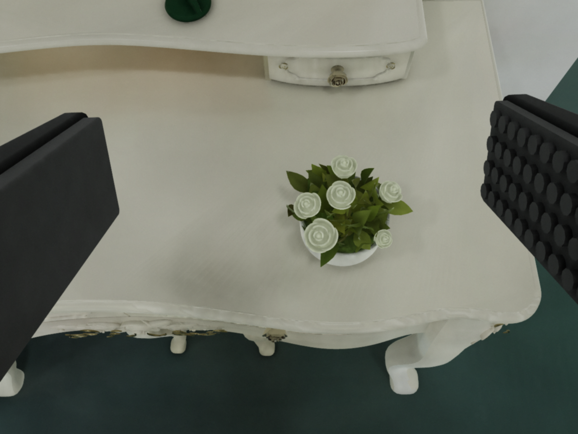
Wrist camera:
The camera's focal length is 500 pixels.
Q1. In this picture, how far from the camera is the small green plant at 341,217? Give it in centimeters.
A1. I'd say 47.9 centimeters.

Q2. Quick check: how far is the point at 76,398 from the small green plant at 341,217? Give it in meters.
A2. That's roughly 1.048 meters.

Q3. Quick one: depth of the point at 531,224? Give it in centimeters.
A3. Around 8.2 centimeters.

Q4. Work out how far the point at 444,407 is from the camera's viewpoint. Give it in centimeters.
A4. 121.4 centimeters, roughly.

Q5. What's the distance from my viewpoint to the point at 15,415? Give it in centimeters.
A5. It's about 122.5 centimeters away.

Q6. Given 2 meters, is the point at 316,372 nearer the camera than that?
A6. Yes.

